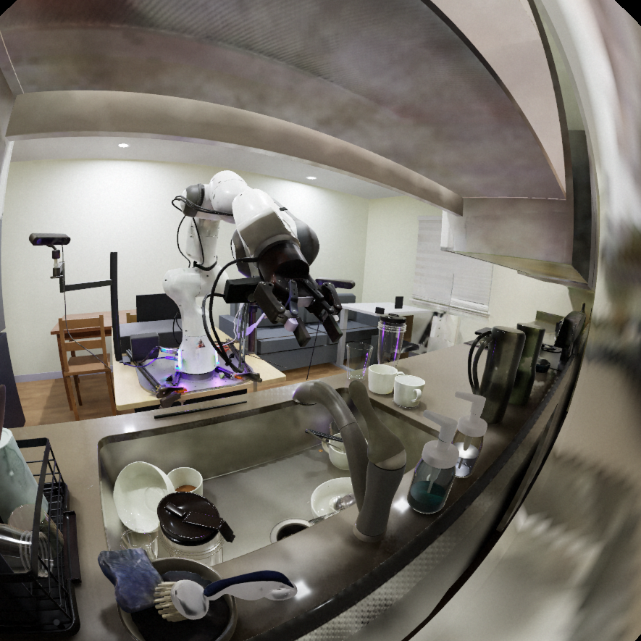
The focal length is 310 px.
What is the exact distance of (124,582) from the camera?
178 millimetres

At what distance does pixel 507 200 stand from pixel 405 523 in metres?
0.689

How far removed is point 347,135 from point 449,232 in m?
0.429

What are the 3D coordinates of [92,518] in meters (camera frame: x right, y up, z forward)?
(-0.347, -0.299, 0.304)

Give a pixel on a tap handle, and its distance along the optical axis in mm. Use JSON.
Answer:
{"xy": [387, 444], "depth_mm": 338}

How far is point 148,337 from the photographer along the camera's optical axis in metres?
1.109

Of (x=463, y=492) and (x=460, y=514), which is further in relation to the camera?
(x=463, y=492)

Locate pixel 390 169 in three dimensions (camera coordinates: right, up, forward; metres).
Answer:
(0.127, 0.271, 0.498)

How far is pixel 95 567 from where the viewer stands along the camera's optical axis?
0.226 meters

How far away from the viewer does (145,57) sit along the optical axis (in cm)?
17.8

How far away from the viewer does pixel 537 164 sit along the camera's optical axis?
0.357 meters

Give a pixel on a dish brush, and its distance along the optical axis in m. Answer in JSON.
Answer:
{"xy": [263, 582], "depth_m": 0.238}

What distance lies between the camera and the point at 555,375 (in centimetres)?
111.0

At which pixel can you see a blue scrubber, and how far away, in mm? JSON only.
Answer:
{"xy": [121, 571], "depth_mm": 190}

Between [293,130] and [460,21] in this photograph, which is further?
[460,21]

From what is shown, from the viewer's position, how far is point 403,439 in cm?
77.9

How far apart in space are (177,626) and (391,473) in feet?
1.004

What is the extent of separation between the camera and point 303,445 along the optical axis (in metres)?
0.886

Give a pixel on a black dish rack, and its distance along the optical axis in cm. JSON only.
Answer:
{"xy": [67, 569], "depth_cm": 19.8}

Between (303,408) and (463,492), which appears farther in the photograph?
(303,408)

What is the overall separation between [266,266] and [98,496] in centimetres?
48.2
